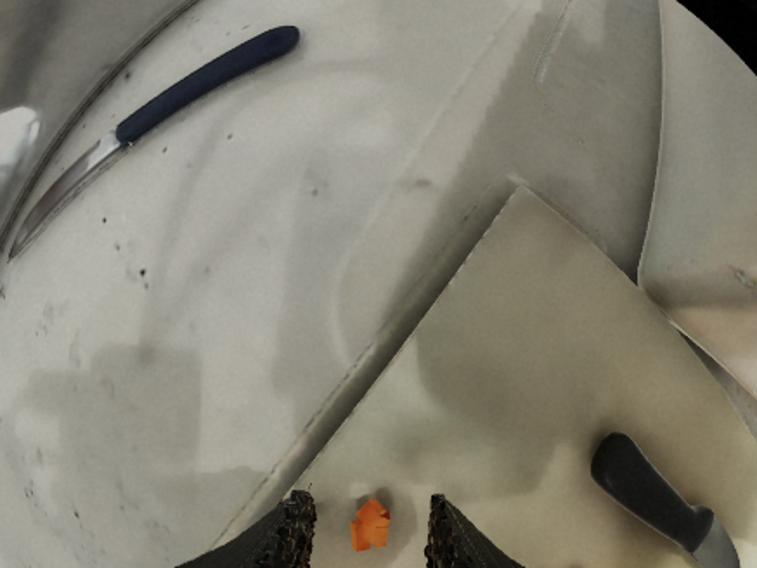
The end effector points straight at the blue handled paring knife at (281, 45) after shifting four centimetres to the left and sixteen centimetres up.
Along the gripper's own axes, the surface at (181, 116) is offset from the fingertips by nine centimetres to the left, thirteen centimetres up and seven centimetres forward.
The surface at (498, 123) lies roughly fifteen centimetres from the fingertips.
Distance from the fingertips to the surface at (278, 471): four centimetres.
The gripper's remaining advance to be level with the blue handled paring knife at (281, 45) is seven centimetres.
